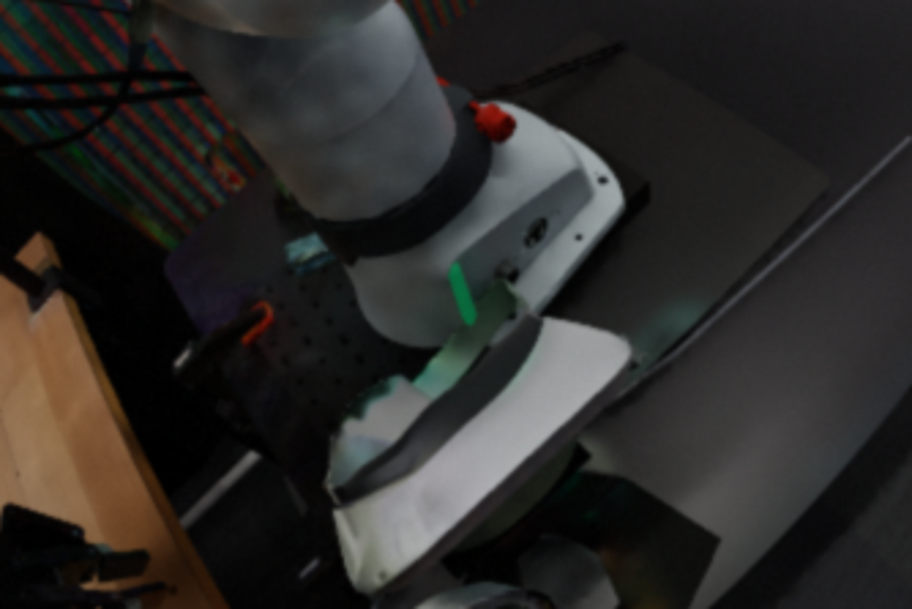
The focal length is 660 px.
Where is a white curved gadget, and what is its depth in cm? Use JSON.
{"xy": [449, 476], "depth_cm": 24.6}
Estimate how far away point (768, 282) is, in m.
0.479
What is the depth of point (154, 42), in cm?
94.2
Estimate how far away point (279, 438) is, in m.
0.543
